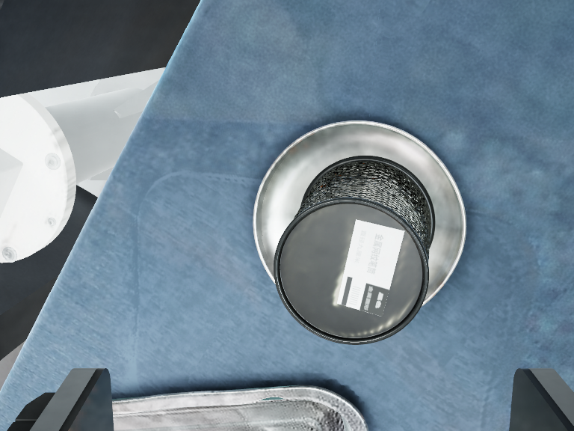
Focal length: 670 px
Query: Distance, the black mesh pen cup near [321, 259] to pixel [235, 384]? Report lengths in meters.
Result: 0.189 m
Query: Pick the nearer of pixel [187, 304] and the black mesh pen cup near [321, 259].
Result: the black mesh pen cup near [321, 259]
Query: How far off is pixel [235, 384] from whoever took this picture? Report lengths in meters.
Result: 0.503 m
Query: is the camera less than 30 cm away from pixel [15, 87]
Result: no
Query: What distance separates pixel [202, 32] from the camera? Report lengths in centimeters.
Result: 43.4 cm
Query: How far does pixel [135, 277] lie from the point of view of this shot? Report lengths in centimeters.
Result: 49.4 cm
